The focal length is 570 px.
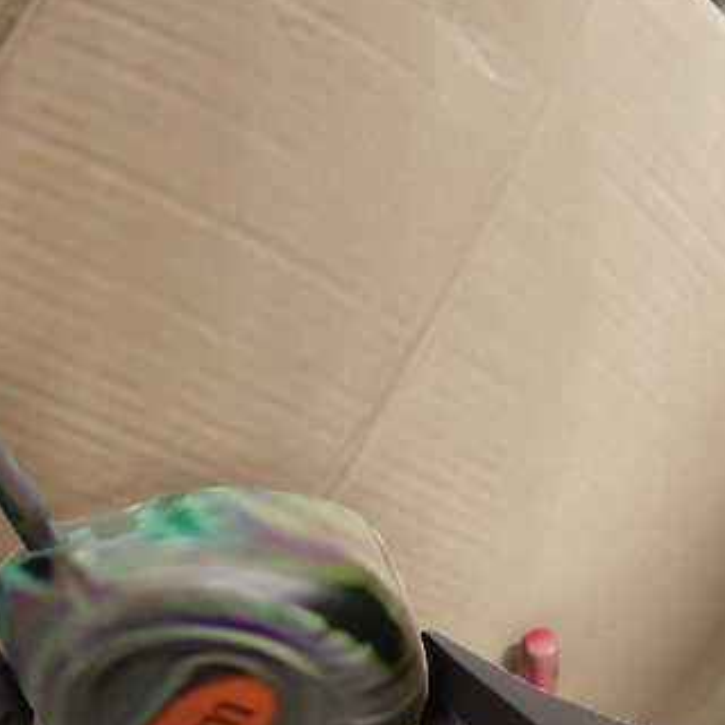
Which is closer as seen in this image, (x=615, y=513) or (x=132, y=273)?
(x=132, y=273)

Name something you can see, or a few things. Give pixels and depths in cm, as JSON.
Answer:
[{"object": "tape measure", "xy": [177, 701], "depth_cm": 7.2}]

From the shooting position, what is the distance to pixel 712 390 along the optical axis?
140 mm

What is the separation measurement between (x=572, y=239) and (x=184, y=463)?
0.10 metres

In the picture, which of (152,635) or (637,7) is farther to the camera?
(637,7)

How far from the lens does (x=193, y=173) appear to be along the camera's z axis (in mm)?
94

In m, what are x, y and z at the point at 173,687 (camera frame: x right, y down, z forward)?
(-0.026, 0.048, 0.071)

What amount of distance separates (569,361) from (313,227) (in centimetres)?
6.5

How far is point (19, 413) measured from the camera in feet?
0.31

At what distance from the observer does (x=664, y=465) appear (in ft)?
0.46

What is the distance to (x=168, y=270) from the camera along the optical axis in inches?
3.81

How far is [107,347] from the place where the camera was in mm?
97

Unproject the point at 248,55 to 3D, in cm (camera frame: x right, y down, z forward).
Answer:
(-1.8, -5.6, 9.2)

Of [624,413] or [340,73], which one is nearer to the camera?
[340,73]

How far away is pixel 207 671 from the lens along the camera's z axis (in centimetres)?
7.3

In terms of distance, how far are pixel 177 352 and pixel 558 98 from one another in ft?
0.32

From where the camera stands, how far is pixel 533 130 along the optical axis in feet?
0.37

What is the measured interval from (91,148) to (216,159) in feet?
0.07
